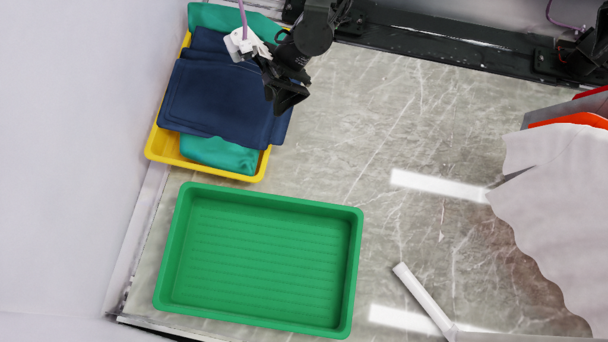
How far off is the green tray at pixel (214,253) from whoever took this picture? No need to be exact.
Its depth is about 37 inches.
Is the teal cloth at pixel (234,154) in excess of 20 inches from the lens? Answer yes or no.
yes
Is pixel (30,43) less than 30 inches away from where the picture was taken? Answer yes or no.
yes
